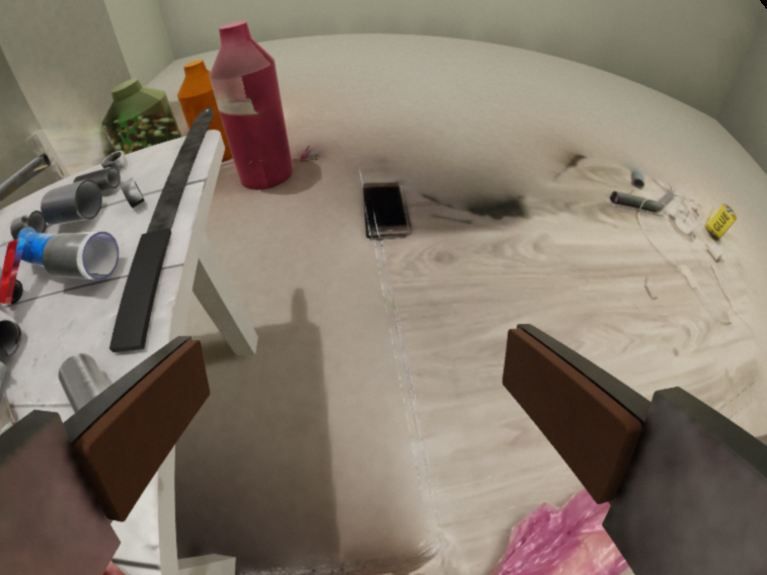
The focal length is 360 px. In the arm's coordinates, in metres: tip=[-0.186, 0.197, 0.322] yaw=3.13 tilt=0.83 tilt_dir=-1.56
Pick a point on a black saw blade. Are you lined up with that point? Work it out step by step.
Black saw blade: at (149, 263)
Going straight down, the gripper lands at: (363, 488)
Offset right in the image ≈ -0.137 m
Offset up in the image ≈ 0.112 m
Image right, in the arm's axes = (cos(yaw), sin(yaw)) = (cos(3.13), sin(3.13)) = (-1.000, 0.012)
Image up, in the arm's axes = (-sin(yaw), cos(yaw)) = (-0.012, -1.000)
Move = offset right · image right + offset up · image up = -0.137 · (-1.000, 0.012) + 0.112 · (-0.012, -1.000) = (0.136, -0.114) m
Target = tip + move = (-0.186, 0.197) + (0.136, -0.114) = (-0.050, 0.083) m
Length of the move = √(0.136² + (-0.114)²) = 0.177 m
Lined up (within 0.02 m)? 0.177 ≥ 0.02, so no
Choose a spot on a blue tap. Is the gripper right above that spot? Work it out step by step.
Blue tap: at (37, 248)
Going straight down, the gripper lands at: (363, 488)
Offset right in the image ≈ -0.248 m
Offset up in the image ≈ 0.128 m
Image right, in the arm's axes = (cos(yaw), sin(yaw)) = (cos(3.13), sin(3.13)) = (-1.000, 0.012)
Image up, in the arm's axes = (-sin(yaw), cos(yaw)) = (-0.012, -1.000)
Move = offset right · image right + offset up · image up = -0.248 · (-1.000, 0.012) + 0.128 · (-0.012, -1.000) = (0.246, -0.131) m
Target = tip + move = (-0.186, 0.197) + (0.246, -0.131) = (0.060, 0.066) m
Length of the move = √(0.246² + (-0.131)²) = 0.279 m
Lined up (within 0.02 m)? 0.279 ≥ 0.02, so no
